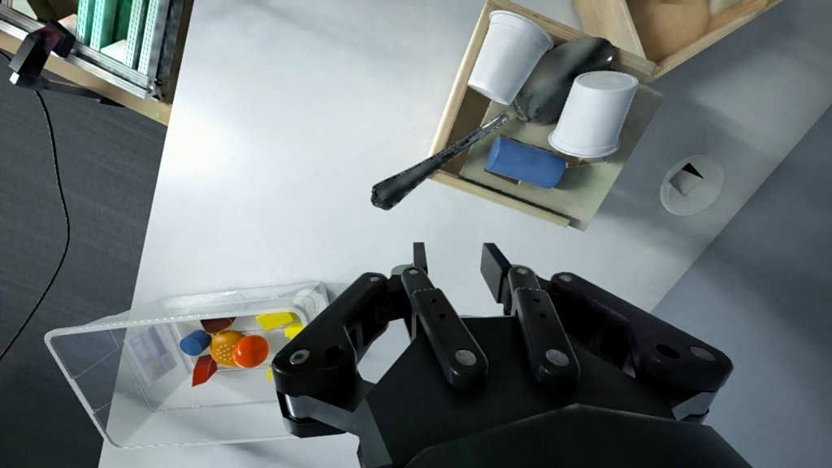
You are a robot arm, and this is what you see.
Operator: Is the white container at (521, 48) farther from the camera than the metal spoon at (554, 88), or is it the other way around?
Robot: That's the metal spoon.
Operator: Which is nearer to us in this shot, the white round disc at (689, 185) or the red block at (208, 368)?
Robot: The white round disc is closer.
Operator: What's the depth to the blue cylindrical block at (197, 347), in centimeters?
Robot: It's roughly 42.3 cm from the lens.
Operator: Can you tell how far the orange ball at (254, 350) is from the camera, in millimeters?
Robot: Looks like 402 mm.
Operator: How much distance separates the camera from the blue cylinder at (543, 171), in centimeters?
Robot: The depth is 20.9 cm.
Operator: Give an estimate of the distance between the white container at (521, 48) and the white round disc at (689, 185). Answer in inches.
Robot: Around 14.5 in, point to point.
